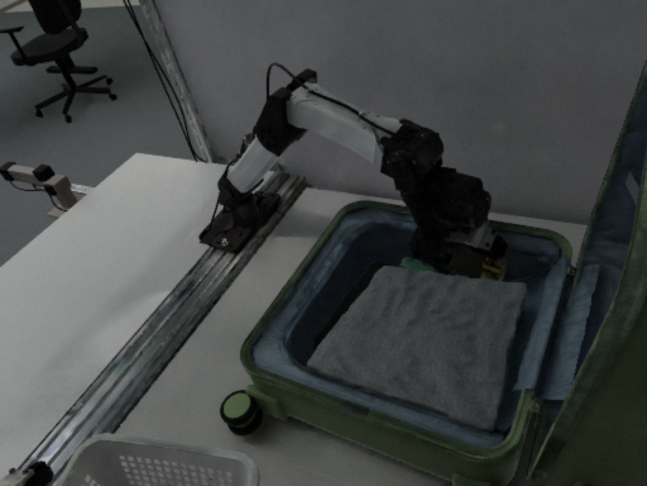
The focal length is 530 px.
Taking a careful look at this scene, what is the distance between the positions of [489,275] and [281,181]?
607 millimetres

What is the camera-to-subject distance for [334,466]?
766 mm

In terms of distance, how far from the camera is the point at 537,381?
66.9 centimetres

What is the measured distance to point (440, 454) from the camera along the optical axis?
65.6 cm

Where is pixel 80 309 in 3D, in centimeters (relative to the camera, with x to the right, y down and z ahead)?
(-51.1, 13.9, 110.9)

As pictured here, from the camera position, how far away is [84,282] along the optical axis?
1.173 meters

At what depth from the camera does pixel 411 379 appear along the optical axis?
2.322 ft

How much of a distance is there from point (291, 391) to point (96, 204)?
0.923 m

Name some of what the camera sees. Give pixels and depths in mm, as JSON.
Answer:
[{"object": "white plastic basket", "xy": [102, 468], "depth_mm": 742}, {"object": "gray folded cloth", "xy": [456, 324], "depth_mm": 760}]

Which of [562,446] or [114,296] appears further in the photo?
[114,296]

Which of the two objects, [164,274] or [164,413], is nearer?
[164,413]

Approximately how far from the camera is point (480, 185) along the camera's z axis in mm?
745

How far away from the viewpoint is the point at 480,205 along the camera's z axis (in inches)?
29.69

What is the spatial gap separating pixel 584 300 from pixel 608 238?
0.417 feet

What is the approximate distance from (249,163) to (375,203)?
0.253m

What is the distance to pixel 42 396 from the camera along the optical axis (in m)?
0.954

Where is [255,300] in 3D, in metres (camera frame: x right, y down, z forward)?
(-0.134, 0.114, 1.047)

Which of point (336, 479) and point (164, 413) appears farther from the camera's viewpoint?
point (164, 413)
